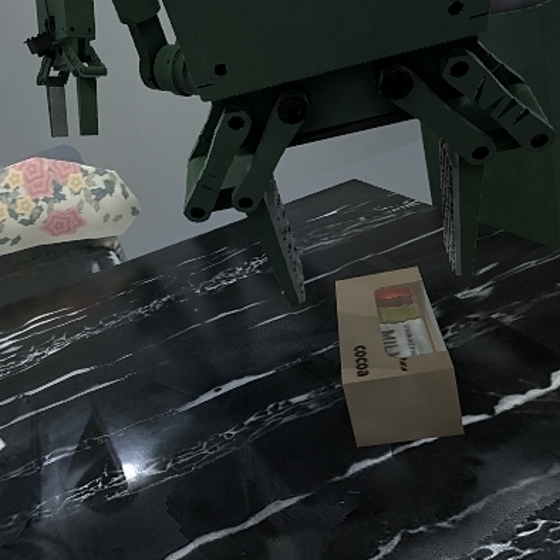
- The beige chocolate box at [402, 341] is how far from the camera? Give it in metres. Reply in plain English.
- 0.283 meters from the camera.
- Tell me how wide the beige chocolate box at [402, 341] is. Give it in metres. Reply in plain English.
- Best guess: 0.045 meters.
